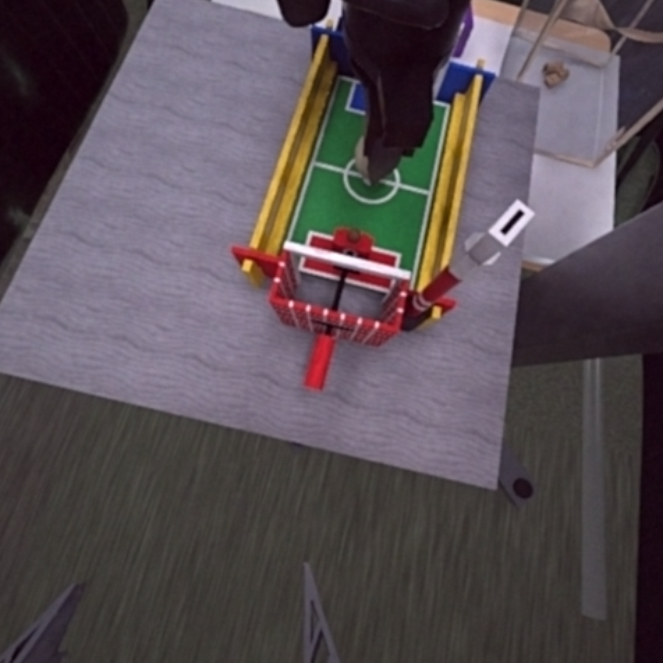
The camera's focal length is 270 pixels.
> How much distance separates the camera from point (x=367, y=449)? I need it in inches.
9.1 inches.
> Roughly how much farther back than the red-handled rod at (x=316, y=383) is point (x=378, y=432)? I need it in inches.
1.6 inches.
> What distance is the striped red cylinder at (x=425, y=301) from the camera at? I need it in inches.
7.2 inches.
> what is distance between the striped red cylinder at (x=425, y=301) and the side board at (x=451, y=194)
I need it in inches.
5.1 inches.
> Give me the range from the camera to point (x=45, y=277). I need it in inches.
10.0 inches.
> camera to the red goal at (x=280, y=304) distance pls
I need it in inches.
7.3 inches.
